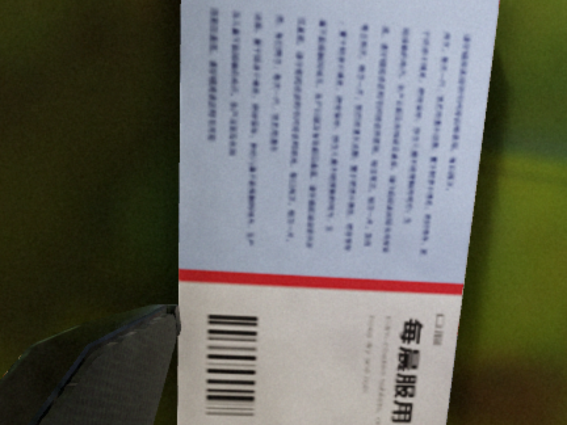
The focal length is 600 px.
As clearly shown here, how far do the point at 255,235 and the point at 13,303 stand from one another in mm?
71

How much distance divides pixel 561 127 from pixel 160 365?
0.105 m

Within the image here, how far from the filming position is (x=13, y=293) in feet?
0.539

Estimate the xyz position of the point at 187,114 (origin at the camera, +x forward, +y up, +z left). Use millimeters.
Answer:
(124, 19, 18)

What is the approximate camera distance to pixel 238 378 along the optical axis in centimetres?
13.9

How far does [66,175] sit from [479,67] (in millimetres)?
99

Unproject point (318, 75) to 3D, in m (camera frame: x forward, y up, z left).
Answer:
(0.119, 0.027, -0.008)

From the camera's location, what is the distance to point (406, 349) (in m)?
0.133

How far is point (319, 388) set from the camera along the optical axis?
0.138 metres

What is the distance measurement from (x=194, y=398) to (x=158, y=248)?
3.8 cm

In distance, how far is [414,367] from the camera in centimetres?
13.4

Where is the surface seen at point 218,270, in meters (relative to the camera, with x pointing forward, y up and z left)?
(0.132, -0.012, 0.012)

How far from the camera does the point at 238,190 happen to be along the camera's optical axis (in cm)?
12.7

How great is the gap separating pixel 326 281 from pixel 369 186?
2.3 centimetres

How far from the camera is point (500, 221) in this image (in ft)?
0.479

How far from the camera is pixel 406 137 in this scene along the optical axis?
0.120 metres

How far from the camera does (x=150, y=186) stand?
153mm
